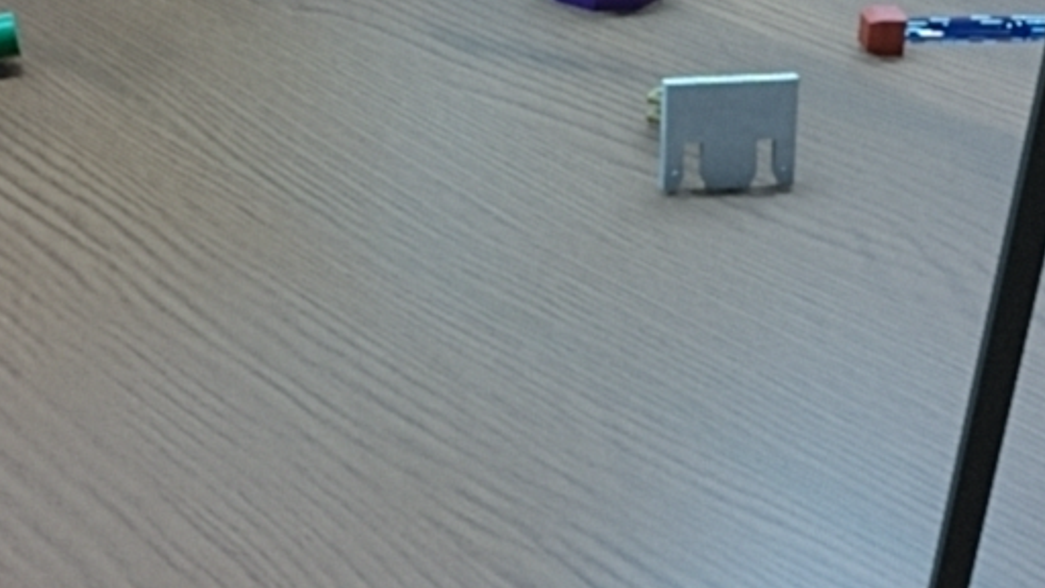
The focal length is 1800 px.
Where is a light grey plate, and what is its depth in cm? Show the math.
Location: (719, 127)
Edge pixels: (661, 135), (795, 129)
Apparent span = sqrt((795 - 661)**2 + (135 - 129)**2) = 134 px
Physical span ~ 4.0 cm
Depth = focal length * physical span / apparent span = 1800 * 4.0 / 134 = 53.7 cm
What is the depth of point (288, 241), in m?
0.503
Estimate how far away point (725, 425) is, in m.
0.422
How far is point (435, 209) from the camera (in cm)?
52.1
